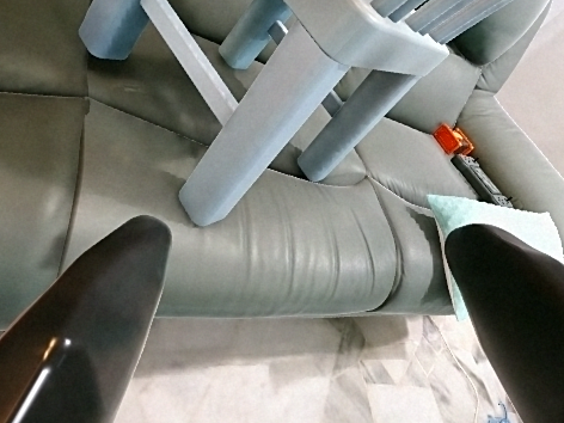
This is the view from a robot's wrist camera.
Moving forward 500 mm along where it's aimed, does the hand stay short of the light blue chair located at x=337, y=12?
A) No B) Yes
-> A
What's the horizontal offset of point x=283, y=299 from the tool tip in this view?
-> 11 mm left
Checking alignment with the light blue chair located at x=337, y=12: does the arm go left or right?
A) left B) right
-> B
How far are the tips of the gripper jaws from point x=262, y=86?
A) 251 mm B) 165 mm
-> A
